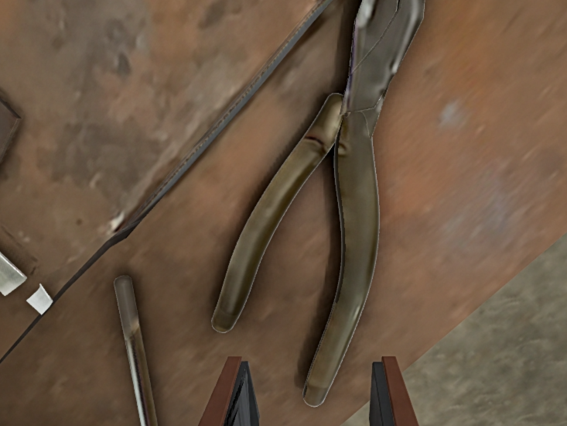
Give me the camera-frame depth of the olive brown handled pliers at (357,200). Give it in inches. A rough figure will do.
Approx. 6 inches
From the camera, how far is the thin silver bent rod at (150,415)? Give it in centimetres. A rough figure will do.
Approx. 20 centimetres
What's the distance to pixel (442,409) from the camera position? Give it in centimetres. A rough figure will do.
Approx. 73 centimetres
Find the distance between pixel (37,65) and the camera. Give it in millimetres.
Approx. 167 millimetres
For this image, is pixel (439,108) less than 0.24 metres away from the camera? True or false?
True
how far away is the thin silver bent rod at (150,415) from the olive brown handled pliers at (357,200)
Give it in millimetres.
Approx. 160 millimetres
